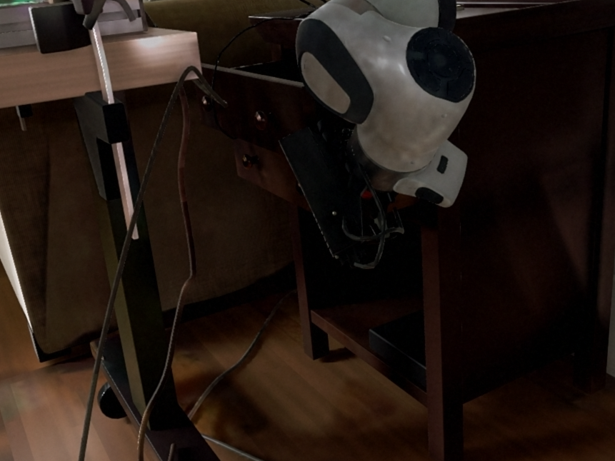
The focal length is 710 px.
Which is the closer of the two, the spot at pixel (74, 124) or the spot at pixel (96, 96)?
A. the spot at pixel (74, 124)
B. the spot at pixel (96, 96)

B

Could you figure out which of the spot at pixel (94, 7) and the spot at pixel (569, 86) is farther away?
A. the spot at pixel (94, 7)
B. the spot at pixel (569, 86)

B

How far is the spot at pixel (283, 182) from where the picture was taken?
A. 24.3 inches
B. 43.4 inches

B

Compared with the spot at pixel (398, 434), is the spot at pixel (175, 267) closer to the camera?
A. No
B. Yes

A

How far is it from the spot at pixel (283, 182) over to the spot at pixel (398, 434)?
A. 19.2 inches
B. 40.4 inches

A

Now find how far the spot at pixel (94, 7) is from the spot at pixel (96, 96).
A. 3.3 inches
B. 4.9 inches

A

